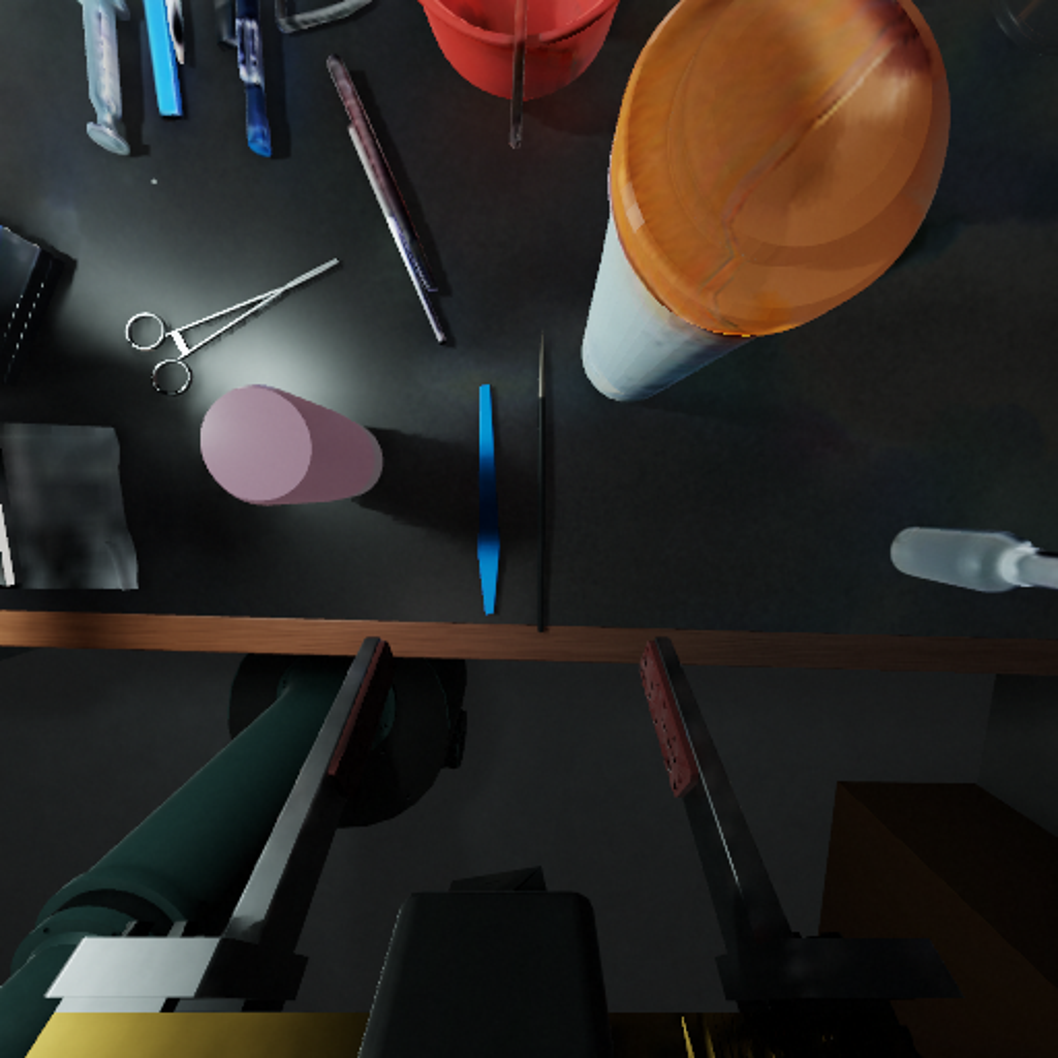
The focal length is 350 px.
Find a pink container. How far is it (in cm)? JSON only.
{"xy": [282, 426], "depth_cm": 14.0}
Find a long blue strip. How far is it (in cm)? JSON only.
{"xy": [492, 542], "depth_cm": 21.6}
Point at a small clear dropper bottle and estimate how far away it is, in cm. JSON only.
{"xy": [972, 556], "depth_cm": 17.7}
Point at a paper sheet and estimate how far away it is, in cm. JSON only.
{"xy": [77, 505], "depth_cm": 21.4}
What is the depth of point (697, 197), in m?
0.077
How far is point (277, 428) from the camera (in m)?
0.140
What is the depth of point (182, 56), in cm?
18.7
